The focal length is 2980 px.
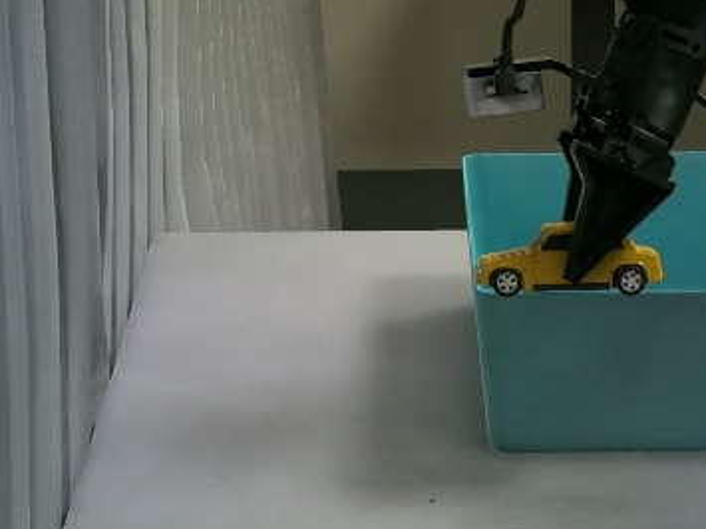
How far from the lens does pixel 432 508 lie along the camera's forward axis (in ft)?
5.701

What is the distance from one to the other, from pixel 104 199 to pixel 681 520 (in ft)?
1.374

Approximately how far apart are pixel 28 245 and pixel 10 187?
78 mm

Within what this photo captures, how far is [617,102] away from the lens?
5.493ft

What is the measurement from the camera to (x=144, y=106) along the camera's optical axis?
2.174m

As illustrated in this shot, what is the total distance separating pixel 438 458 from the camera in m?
1.816

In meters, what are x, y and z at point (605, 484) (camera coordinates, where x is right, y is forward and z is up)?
(0.150, 1.770, -0.131)

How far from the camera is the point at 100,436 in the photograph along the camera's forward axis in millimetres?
1862

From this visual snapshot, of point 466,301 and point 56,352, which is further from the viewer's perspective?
point 466,301

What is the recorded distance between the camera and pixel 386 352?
200.9 cm

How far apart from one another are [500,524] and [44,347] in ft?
0.952

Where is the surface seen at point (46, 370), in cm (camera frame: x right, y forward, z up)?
(-16.7, 162.5, -5.8)

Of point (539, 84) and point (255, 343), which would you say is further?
point (255, 343)

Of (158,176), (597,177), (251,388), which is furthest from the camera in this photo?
(158,176)

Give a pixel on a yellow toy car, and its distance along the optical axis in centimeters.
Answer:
(547,267), 168.6 centimeters

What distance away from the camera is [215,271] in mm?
2194

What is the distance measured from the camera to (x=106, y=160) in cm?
185.6

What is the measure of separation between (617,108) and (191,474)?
0.349 m
